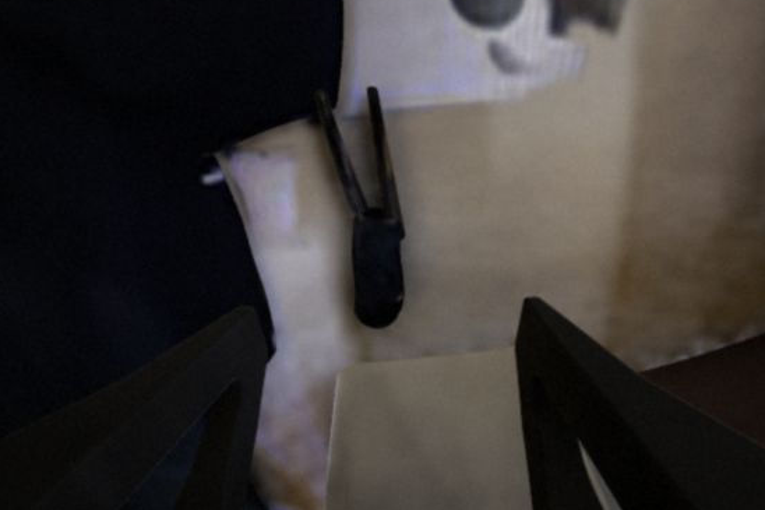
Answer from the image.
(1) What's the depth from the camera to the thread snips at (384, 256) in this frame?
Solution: 126 mm
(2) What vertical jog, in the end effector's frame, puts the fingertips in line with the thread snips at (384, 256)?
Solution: Down: 13 mm
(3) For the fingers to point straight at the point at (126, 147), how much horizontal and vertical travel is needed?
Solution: Left: 85 mm, then up: 25 mm
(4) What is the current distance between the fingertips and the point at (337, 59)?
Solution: 76 mm
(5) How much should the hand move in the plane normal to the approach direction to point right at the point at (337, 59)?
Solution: Left: 17 mm, then up: 42 mm
